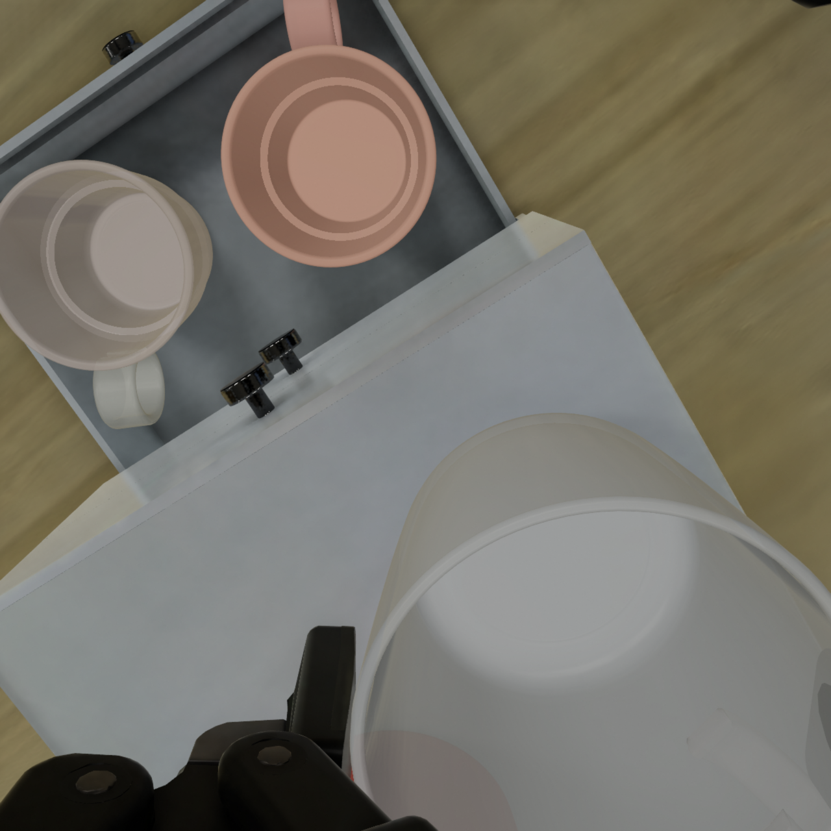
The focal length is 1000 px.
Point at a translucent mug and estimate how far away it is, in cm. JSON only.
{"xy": [132, 285], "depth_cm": 36.1}
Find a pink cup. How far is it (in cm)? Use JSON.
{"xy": [306, 191], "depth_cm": 35.2}
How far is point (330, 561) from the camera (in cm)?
22.0
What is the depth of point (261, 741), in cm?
11.3
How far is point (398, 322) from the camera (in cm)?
24.8
